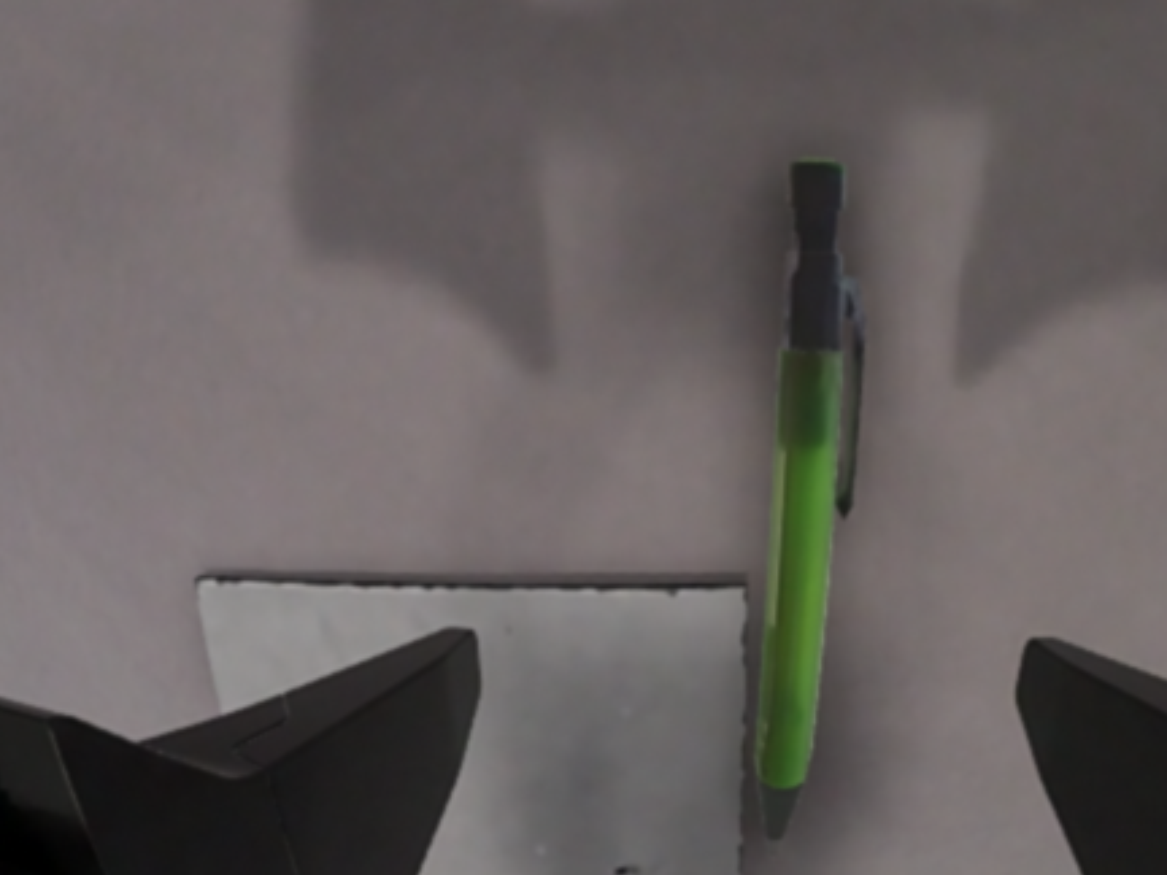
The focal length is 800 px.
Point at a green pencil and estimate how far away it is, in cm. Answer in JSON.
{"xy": [790, 592], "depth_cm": 15.4}
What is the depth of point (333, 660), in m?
0.170
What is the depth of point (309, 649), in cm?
16.9
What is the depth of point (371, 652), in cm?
16.9
